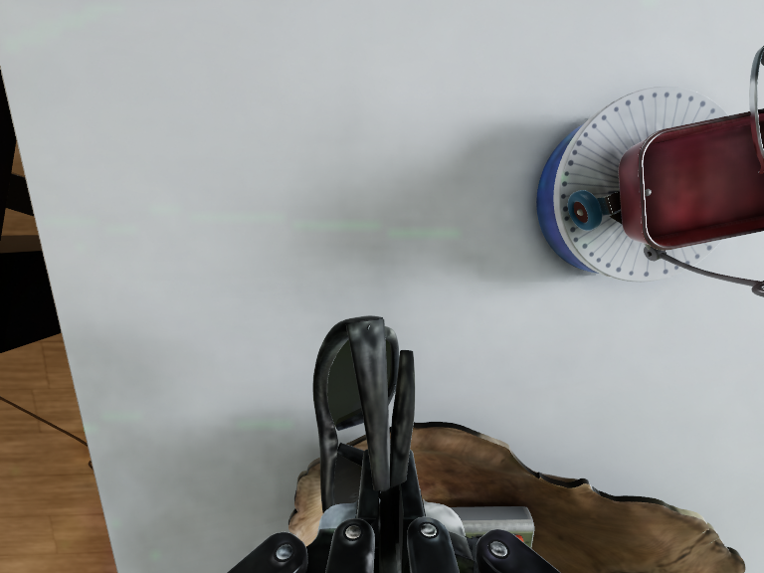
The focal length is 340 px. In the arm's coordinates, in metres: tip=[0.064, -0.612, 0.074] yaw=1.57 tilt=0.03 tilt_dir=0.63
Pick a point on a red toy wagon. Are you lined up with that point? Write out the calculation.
Red toy wagon: at (667, 169)
Going straight down, the gripper lands at: (383, 374)
Error right in the picture: about 0.130 m
Error up in the picture: about 0.126 m
Picture right, in the arm's axes = (cos(yaw), sin(yaw)) = (cos(1.57), sin(1.57)) = (0.001, 1.000)
Picture up, in the arm's axes = (-sin(yaw), cos(yaw)) = (-1.000, 0.001)
Move = error right * picture right + error up * picture up = 0.130 * (0.001, 1.000) + 0.126 * (-1.000, 0.001) = (-0.126, 0.130) m
Target = tip + move = (0.064, -0.612) + (-0.126, 0.130) = (-0.062, -0.482) m
Length of the move = sqrt((-0.126)^2 + 0.130^2) = 0.181 m
Lined up (within 0.02 m)? 0.181 >= 0.02, so no
